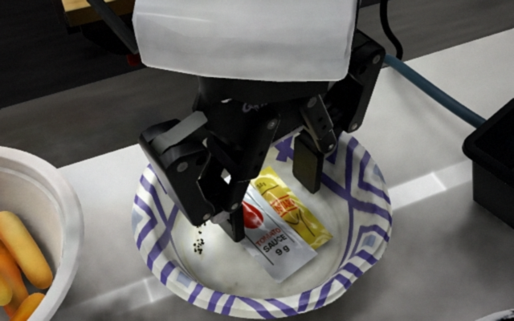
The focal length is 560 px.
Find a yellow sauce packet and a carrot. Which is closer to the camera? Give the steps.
Yellow sauce packet: at (276, 188), depth: about 37.3 cm
Carrot: at (13, 234), depth: about 32.7 cm
Comparison: 32.7 < 37.3
Closer to the camera: carrot
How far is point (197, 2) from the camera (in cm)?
15.6
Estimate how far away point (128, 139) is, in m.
1.598
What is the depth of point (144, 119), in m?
1.651
